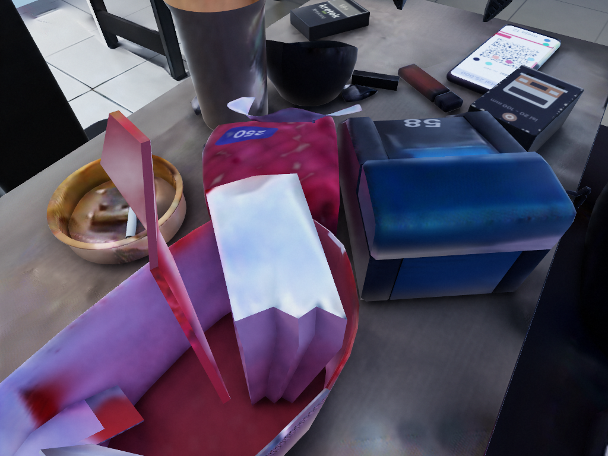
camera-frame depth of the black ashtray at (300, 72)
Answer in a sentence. The black ashtray at (300, 72) has a depth from the camera of 35.7 centimetres.
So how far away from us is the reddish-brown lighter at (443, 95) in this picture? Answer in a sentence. Along the camera's viewing axis, the reddish-brown lighter at (443, 95) is 39.5 centimetres out.
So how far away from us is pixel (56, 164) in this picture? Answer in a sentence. The z-distance from the camera to pixel (56, 164) is 35.1 centimetres.
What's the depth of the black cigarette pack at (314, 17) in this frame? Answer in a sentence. Measured from the camera, the black cigarette pack at (314, 17) is 48.7 centimetres away.
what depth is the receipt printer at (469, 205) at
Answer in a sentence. The distance from the camera to the receipt printer at (469, 205) is 20.7 centimetres.
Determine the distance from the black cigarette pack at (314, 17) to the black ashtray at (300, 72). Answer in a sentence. The actual distance between the black cigarette pack at (314, 17) and the black ashtray at (300, 72) is close to 17.8 centimetres.
